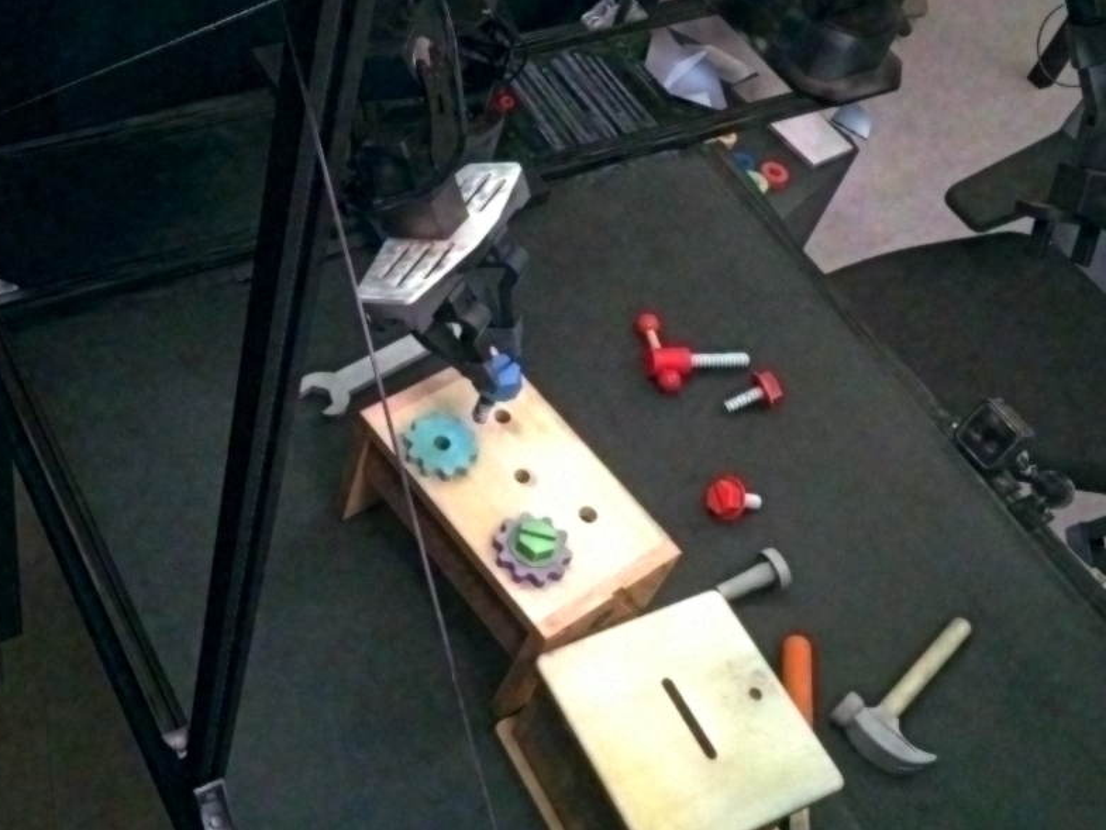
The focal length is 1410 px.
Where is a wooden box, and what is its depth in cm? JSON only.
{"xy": [643, 699], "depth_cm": 90.7}
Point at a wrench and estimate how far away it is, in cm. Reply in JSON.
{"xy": [327, 383], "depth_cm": 116.1}
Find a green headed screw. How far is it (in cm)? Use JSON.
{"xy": [536, 546], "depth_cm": 92.5}
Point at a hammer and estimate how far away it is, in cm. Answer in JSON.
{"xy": [879, 732], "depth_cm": 102.1}
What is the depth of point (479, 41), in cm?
120.1
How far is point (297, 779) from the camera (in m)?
0.953
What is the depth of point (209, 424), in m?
1.127
